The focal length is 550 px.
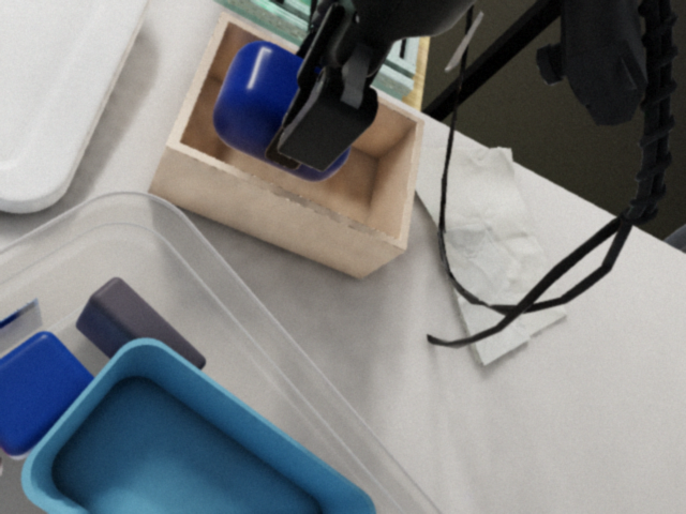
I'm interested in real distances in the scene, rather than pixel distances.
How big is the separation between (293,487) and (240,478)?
0.099 feet

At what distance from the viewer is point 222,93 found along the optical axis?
0.319 meters

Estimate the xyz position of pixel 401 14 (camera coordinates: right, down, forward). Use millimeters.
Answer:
(24, -102, 228)

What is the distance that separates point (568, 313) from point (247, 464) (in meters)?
0.351

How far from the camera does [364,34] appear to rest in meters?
0.240

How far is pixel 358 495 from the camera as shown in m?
0.271

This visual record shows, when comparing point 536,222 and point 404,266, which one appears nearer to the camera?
point 404,266

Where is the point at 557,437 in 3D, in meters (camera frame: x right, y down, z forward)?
(0.179, 0.150, 0.454)

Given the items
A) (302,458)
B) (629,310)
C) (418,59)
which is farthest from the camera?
(418,59)

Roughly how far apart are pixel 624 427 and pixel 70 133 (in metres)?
0.506

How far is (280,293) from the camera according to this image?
380 millimetres

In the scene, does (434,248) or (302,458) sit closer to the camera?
(302,458)

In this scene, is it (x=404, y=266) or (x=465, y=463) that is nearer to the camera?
(x=465, y=463)

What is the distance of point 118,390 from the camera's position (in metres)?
0.271

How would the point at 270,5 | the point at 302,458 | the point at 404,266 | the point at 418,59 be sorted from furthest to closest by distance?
the point at 418,59, the point at 270,5, the point at 404,266, the point at 302,458

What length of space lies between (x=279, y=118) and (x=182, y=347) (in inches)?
5.53

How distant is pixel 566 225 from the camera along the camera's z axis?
0.557m

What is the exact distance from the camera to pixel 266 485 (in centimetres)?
28.8

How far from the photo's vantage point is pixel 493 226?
494 mm

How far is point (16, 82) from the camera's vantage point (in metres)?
0.328

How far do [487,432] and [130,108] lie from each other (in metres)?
0.354

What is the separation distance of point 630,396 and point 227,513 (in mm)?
406

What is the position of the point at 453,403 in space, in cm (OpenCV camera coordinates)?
(8.5, 11.2, 41.7)
